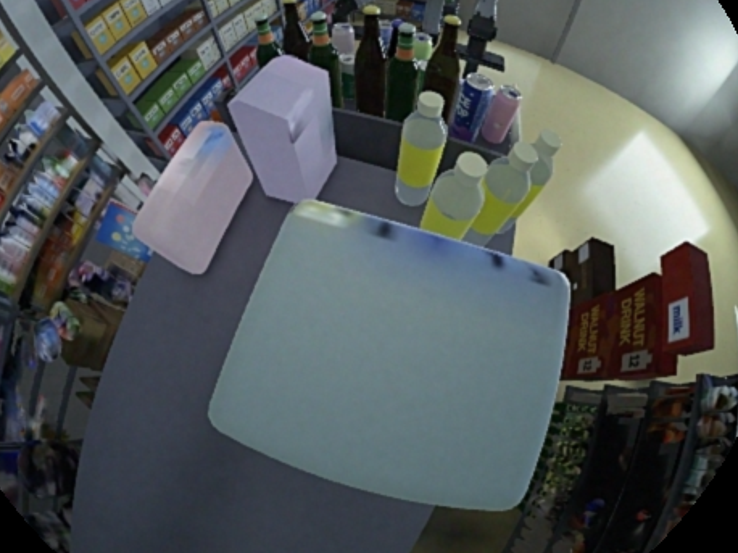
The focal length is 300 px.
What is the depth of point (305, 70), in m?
0.405
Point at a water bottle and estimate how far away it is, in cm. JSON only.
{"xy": [451, 207], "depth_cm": 34.0}
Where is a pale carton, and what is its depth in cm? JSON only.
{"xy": [195, 200], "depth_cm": 44.8}
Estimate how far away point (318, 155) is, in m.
0.522
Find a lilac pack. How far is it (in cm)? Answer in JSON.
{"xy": [284, 162], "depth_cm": 46.9}
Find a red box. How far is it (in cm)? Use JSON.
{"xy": [684, 299], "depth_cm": 59.9}
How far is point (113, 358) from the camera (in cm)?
46.1
